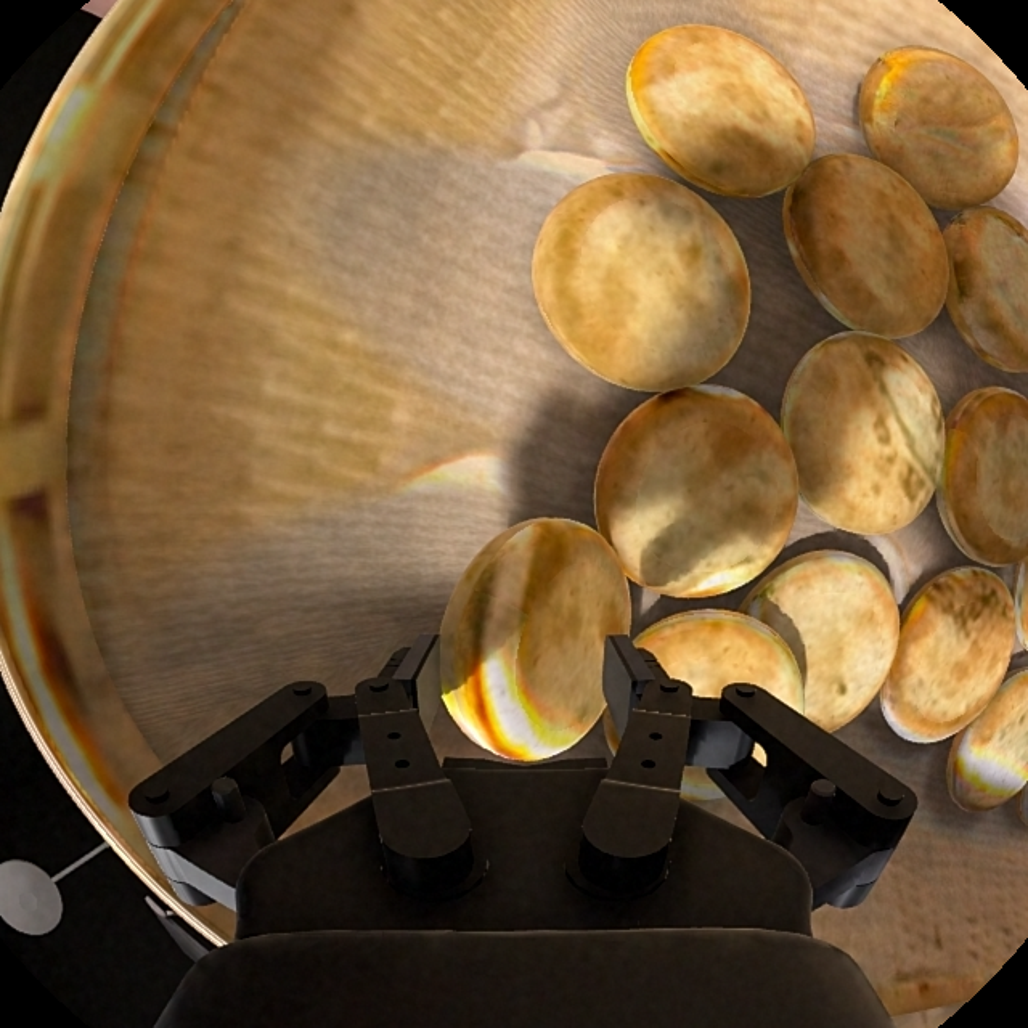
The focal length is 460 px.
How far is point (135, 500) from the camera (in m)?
0.10
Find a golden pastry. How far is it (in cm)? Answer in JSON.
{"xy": [495, 614], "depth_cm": 13.7}
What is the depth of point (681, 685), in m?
0.10
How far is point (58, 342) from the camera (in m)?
0.07
